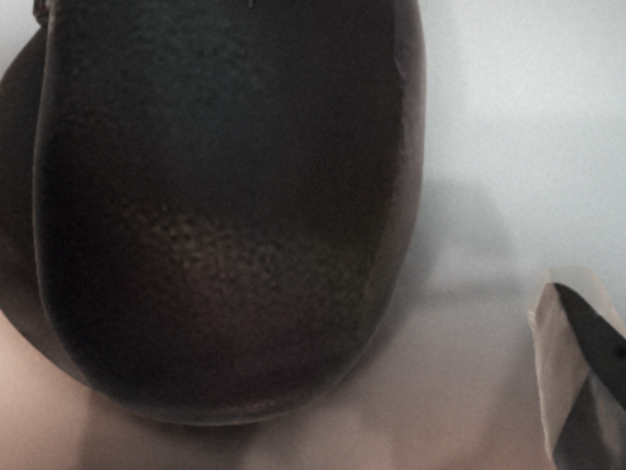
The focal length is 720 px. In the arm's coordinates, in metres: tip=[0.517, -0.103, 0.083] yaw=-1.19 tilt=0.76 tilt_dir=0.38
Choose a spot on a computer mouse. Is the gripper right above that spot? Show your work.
Computer mouse: at (205, 113)
Where the gripper would land: (250, 282)
Offset right in the picture ≈ -0.003 m
Offset up in the picture ≈ 0.024 m
Picture right, in the arm's axes = (cos(yaw), sin(yaw)) = (cos(-1.19), sin(-1.19)) = (0.372, -0.928)
Picture up, in the arm's axes = (-sin(yaw), cos(yaw)) = (0.928, 0.372)
Move = offset right × picture right + offset up × picture up = -0.003 × (0.372, -0.928) + 0.024 × (0.928, 0.372) = (0.021, 0.012) m
New position = tip + move = (0.517, -0.103) + (0.021, 0.012) = (0.538, -0.091) m
Distance to move = √(0.021² + 0.012²) = 0.024 m
Lined up (within 0.02 m)? 0.024 ≥ 0.02, so no
